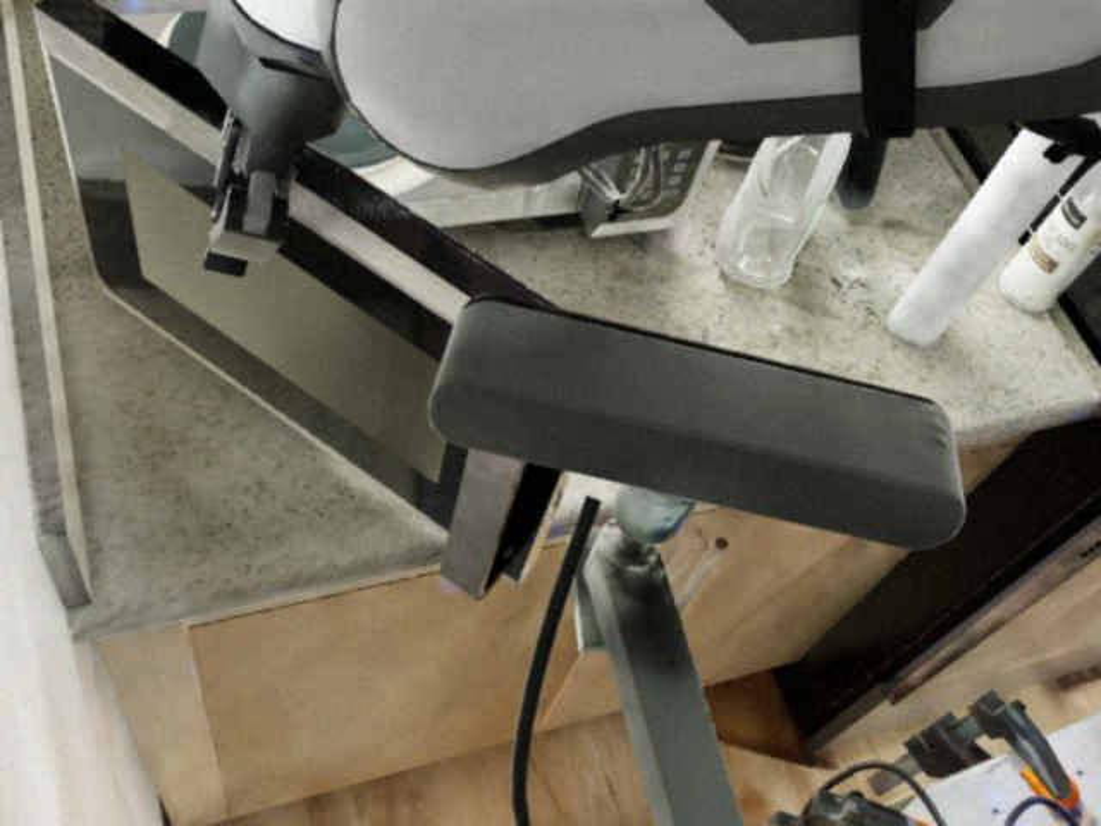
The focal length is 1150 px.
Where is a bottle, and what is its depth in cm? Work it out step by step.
Pixel: (1064, 257)
Edges: (1043, 221), (1091, 261)
Size in the image = √((1091 - 1043)² + (261 - 221)²) = 62 px
Physical size ≈ 5.2 cm
Distance from the camera = focal length × physical size / size in the image = 1150 × 5.2 / 62 = 96.5 cm
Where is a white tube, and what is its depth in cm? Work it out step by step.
Pixel: (1000, 229)
Edges: (956, 220), (1002, 258)
Size in the image = √((1002 - 956)² + (258 - 220)²) = 60 px
Physical size ≈ 4.7 cm
Distance from the camera = focal length × physical size / size in the image = 1150 × 4.7 / 60 = 90.1 cm
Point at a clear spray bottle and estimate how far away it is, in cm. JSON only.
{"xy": [783, 217], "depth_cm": 92.4}
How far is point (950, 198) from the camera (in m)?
1.11
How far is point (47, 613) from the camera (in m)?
0.66
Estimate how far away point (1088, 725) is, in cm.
87.8
